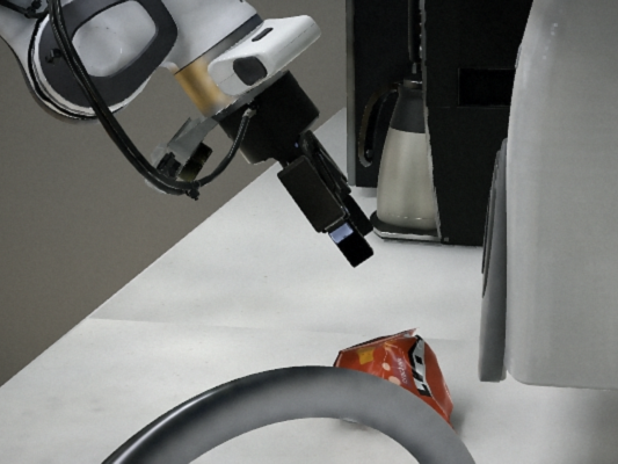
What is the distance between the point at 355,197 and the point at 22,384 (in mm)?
872

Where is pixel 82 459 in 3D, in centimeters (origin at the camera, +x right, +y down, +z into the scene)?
(-19.5, 19.6, 126.5)

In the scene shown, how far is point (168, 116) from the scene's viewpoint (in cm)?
311.3

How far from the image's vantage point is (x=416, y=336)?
1329 mm

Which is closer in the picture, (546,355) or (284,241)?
(546,355)

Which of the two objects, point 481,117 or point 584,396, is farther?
point 481,117

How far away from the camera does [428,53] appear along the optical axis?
1.874 m

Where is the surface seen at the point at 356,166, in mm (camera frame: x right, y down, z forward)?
(71, -98, 2199)

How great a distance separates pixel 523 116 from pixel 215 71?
0.437m

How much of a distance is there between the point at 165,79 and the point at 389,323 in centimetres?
158.1

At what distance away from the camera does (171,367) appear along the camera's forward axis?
149.2 centimetres

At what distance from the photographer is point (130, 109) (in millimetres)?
3129

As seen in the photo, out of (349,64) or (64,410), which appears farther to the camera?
(349,64)

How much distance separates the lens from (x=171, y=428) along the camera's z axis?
1.503ft

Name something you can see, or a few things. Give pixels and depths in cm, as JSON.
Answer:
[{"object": "dispenser", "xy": [492, 261], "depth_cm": 84.2}, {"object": "faucet spout", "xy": [302, 392], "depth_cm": 48.2}]

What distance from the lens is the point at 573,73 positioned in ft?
2.556

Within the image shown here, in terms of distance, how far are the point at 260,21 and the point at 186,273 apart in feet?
2.182

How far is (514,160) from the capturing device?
815mm
